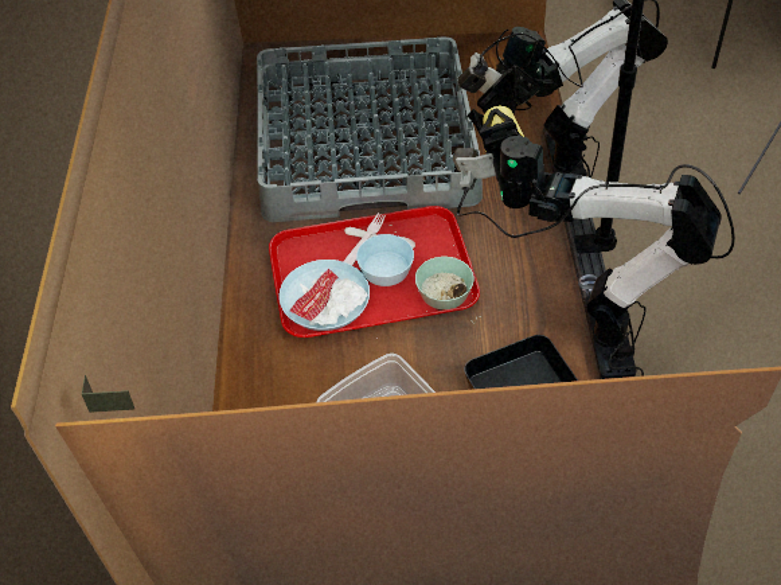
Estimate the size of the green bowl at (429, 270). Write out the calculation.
Actual span ~ 11.9 cm
Edge pixels: (415, 283), (473, 283)
Span in the image = 473 - 415 = 58 px
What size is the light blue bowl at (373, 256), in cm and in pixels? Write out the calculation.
Actual span ~ 11.5 cm
Edge pixels: (357, 260), (412, 260)
Span in the image = 412 - 357 = 55 px
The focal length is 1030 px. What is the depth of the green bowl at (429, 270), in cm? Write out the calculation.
Distance = focal length * actual span / span in the image = 1030 * 11.9 / 58 = 211.3 cm
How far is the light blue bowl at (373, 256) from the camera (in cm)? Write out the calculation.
Distance = focal length * actual span / span in the image = 1030 * 11.5 / 55 = 215.4 cm
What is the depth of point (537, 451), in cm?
124.3
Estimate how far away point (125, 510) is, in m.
1.27
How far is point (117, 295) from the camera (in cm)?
138.5
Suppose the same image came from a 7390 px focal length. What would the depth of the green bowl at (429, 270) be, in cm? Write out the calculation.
Distance = focal length * actual span / span in the image = 7390 * 11.9 / 58 = 1516.2 cm
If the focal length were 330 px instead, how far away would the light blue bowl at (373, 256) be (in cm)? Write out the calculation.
Distance = focal length * actual span / span in the image = 330 * 11.5 / 55 = 69.0 cm
